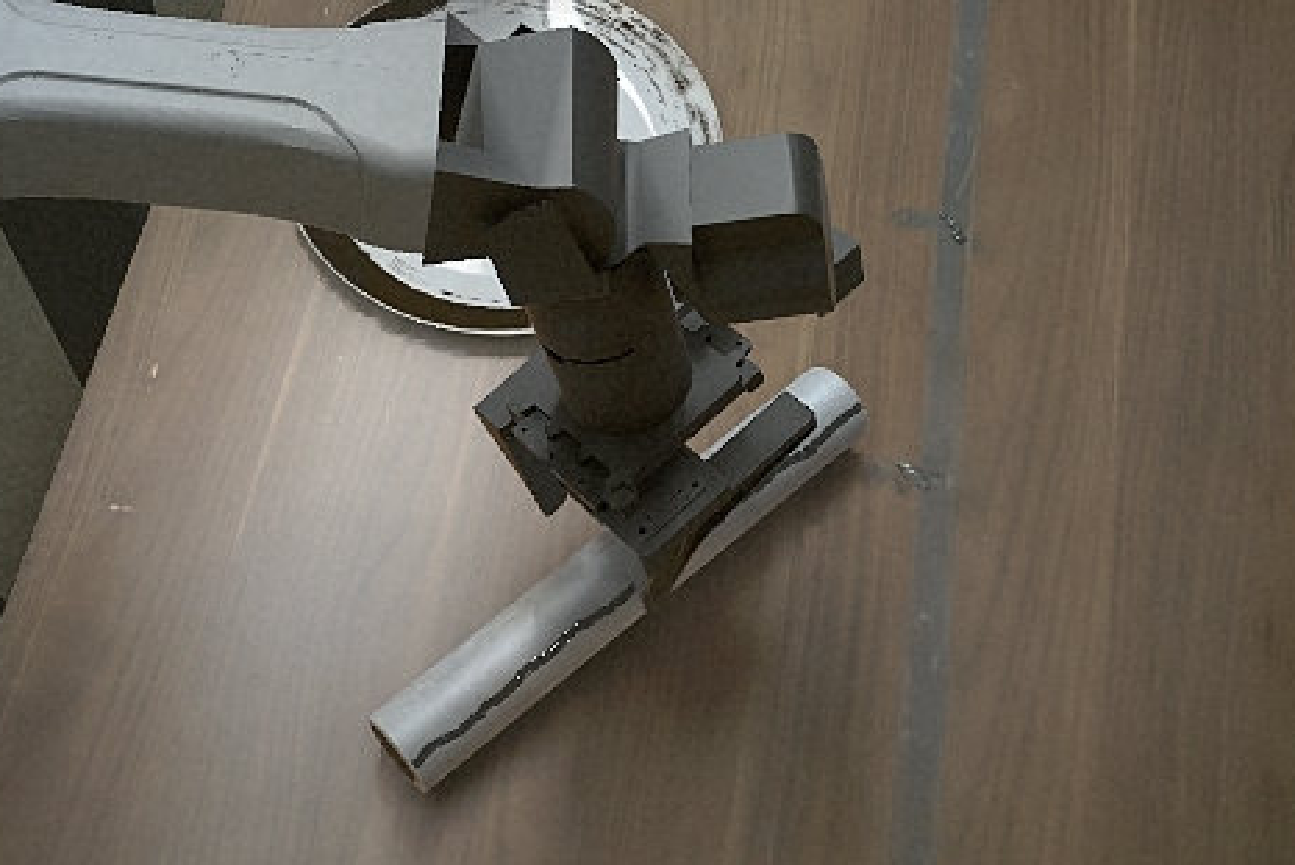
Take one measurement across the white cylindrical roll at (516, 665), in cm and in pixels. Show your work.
True span: about 4.4 cm
Edge pixels: (485, 626), (541, 696)
Span in the image = sqrt((541 - 485)^2 + (696 - 626)^2) = 90 px
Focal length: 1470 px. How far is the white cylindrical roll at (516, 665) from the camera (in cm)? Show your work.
Depth = focal length * true span / span in the image = 1470 * 4.4 / 90 = 71.9 cm
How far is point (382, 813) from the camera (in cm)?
73.2
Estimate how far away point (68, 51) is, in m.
0.478
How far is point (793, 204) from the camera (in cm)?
51.0
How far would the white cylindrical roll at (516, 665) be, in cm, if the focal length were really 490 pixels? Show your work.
Depth = focal length * true span / span in the image = 490 * 4.4 / 90 = 24.0 cm
